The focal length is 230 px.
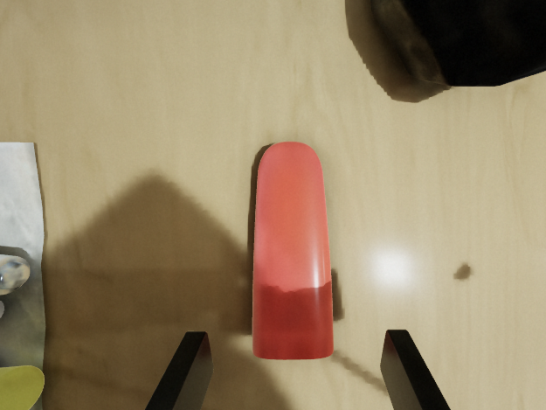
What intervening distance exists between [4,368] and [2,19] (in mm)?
192

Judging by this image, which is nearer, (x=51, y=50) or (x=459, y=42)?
(x=459, y=42)

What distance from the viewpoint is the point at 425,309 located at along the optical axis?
0.401 ft

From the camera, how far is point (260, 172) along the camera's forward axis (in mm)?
119

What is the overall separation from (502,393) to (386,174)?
14.4cm

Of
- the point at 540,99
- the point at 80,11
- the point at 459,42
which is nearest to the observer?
the point at 459,42

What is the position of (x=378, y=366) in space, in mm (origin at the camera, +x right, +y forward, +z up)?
(62, 124, -94)

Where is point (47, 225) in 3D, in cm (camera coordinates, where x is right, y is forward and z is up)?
(-12.7, 14.7, -1.3)

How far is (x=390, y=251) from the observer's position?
12.6 centimetres

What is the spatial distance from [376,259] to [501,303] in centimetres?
7.7

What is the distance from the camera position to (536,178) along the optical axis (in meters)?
0.119

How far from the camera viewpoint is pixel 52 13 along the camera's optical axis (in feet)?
0.499

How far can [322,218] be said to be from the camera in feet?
0.374

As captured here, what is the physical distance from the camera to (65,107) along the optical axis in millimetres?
149

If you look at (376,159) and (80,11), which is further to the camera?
(80,11)

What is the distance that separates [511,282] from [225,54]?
211 mm

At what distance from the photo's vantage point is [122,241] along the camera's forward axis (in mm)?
142

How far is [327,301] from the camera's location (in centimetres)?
11.1

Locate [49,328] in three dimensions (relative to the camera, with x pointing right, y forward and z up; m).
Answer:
(-0.127, 0.145, -0.072)

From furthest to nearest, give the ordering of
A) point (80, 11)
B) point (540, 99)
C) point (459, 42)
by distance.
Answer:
point (80, 11) → point (540, 99) → point (459, 42)

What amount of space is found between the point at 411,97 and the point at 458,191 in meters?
0.060

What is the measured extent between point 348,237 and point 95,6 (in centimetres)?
19.6
